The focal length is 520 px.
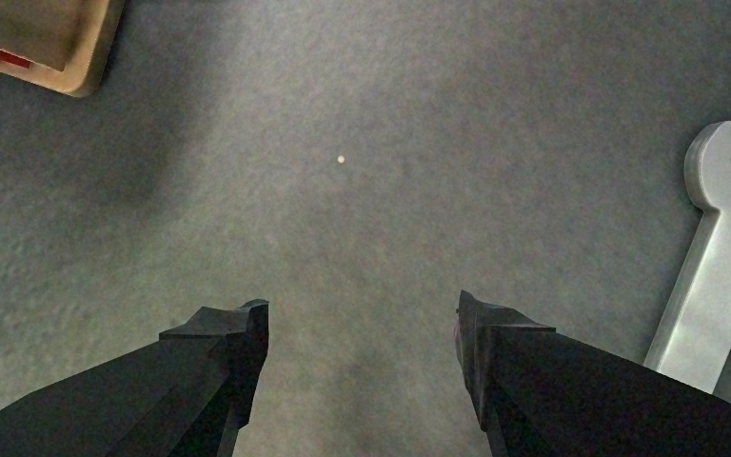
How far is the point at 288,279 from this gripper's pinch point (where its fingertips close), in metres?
0.07

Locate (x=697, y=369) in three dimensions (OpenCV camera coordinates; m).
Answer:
(0.115, 0.049, 0.181)

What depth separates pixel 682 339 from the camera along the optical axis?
0.18 metres

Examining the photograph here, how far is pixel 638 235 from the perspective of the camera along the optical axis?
18.9cm

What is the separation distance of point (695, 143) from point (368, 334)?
0.13 metres

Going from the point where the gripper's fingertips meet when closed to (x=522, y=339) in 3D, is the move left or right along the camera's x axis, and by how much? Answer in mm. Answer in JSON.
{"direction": "right", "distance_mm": 29}

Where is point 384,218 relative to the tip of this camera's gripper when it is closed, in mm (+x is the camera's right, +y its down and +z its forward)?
(7, -24, 60)

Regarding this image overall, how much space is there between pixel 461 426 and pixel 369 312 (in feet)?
0.18

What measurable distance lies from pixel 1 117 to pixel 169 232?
75 millimetres

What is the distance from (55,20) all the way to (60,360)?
0.401 ft

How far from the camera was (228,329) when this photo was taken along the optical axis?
4.06 inches

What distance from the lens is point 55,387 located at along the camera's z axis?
0.244 ft

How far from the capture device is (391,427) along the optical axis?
19.6 cm

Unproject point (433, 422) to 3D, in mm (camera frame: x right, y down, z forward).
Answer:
(25, 73, 196)

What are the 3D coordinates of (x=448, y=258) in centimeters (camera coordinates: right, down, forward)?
(3.1, 1.1, 19.1)

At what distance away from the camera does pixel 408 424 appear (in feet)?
0.64

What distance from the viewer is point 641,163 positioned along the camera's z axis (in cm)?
18.7

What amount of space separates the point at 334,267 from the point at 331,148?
0.143 ft

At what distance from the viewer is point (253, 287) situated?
0.638ft

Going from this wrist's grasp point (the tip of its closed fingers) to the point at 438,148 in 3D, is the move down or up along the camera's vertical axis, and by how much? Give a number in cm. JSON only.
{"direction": "up", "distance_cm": 4.9}

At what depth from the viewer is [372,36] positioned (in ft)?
0.61
